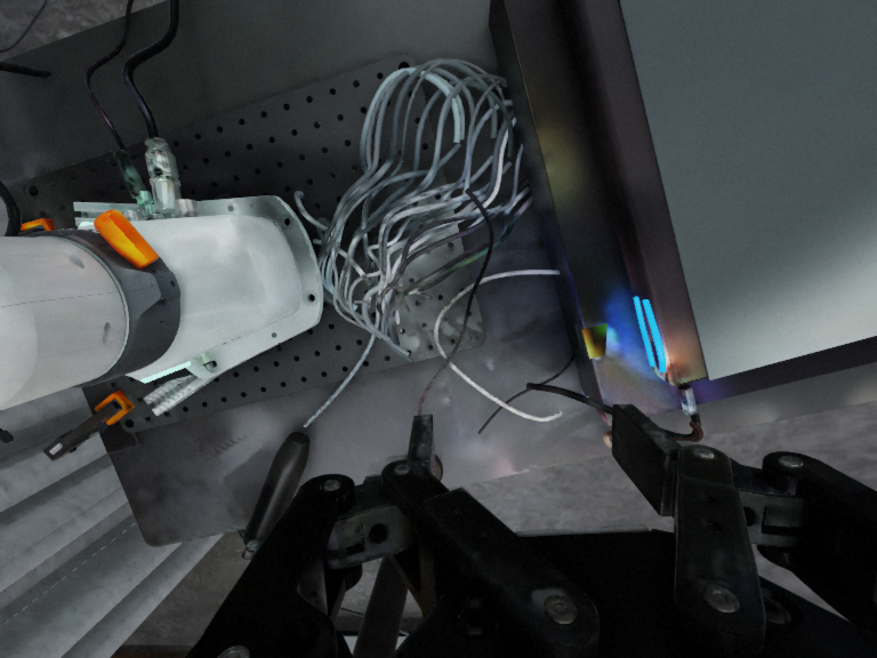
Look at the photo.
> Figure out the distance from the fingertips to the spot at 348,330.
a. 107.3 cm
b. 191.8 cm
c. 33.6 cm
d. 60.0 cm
c
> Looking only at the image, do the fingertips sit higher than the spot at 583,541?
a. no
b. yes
b
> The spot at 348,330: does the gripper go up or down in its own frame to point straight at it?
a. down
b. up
a
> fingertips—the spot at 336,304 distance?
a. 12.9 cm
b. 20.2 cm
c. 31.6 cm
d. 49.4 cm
c
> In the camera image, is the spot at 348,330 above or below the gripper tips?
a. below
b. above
b
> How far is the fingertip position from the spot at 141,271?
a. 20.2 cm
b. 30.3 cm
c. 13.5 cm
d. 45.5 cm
b
